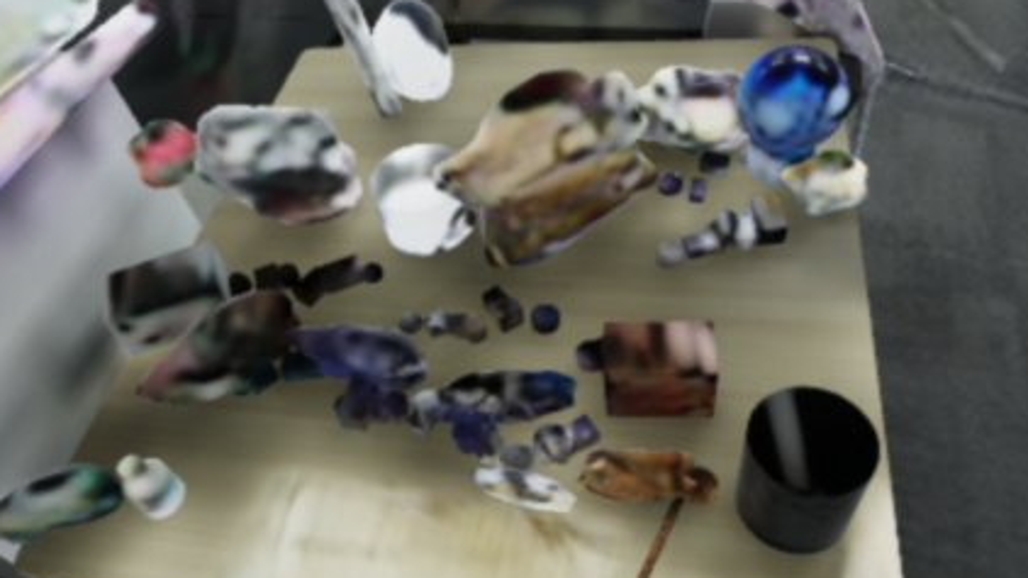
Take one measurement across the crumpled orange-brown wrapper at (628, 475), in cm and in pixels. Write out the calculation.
Actual span ~ 7.4 cm
Edges: (582, 475), (686, 475)
Span in the image = 686 - 582 = 104 px
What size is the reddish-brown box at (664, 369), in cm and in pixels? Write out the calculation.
Actual span ~ 8.2 cm
Edges: (601, 369), (718, 369)
Span in the image = 718 - 601 = 117 px
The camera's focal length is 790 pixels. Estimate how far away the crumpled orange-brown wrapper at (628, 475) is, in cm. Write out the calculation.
Depth = focal length * actual span / span in the image = 790 * 7.4 / 104 = 56.2 cm
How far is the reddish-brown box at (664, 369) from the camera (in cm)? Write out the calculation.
Depth = focal length * actual span / span in the image = 790 * 8.2 / 117 = 55.4 cm
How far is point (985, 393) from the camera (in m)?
1.412
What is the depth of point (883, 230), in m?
1.683
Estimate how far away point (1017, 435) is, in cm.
135.5
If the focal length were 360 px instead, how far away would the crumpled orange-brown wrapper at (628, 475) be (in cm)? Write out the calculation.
Depth = focal length * actual span / span in the image = 360 * 7.4 / 104 = 25.6 cm
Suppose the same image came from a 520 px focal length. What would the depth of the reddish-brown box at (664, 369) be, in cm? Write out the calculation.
Depth = focal length * actual span / span in the image = 520 * 8.2 / 117 = 36.4 cm
